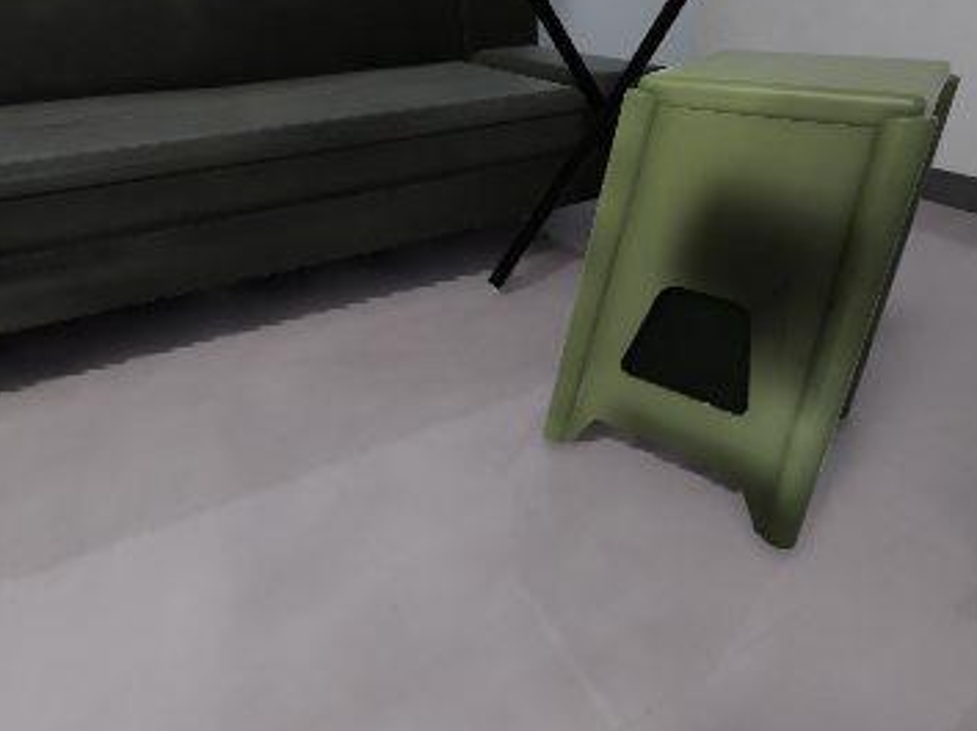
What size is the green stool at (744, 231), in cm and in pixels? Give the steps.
Physical size ≈ 43.3 cm
Opposite edges: (673, 451), (803, 52)
Size in the image = √((803 − 673)² + (451 − 52)²) = 420 px
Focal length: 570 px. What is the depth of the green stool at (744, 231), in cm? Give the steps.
Distance from the camera = focal length × physical size ÷ size in the image = 570 × 43.3 ÷ 420 = 58.8 cm
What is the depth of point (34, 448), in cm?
80.7
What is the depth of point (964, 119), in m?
1.403
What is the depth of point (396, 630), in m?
0.570
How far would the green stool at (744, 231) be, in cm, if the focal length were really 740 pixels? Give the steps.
Distance from the camera = focal length × physical size ÷ size in the image = 740 × 43.3 ÷ 420 = 76.3 cm
